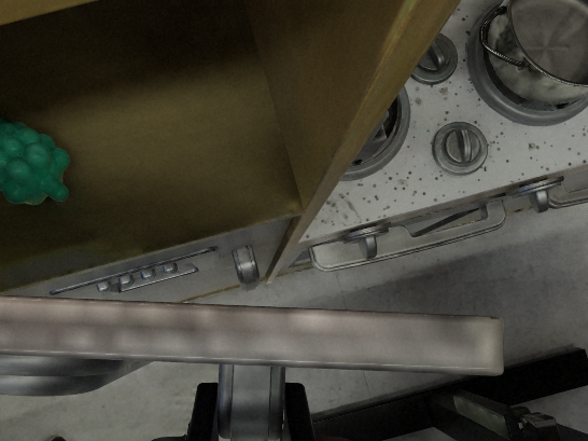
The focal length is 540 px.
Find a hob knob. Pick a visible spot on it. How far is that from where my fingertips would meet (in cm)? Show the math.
Where the fingertips would meet: pixel (250, 410), depth ≈ 17.6 cm
Hob knob: pixel (463, 147), depth ≈ 50.3 cm
Forward = object depth - fingertip depth = 50.3 - 17.6 = 32.7 cm
Right of the fingertips ≈ 20.1 cm
Down from the fingertips ≈ -15.5 cm
Total distance = √(forward² + right² + down²) = √(32.7² + 20.1² + (-15.5)²) = 41.4 cm
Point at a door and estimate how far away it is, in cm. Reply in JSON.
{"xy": [248, 349], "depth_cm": 8.0}
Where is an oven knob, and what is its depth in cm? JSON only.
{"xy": [541, 201], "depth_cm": 55.5}
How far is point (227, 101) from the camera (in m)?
0.336
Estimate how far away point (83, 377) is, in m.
0.122
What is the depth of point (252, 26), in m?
0.336
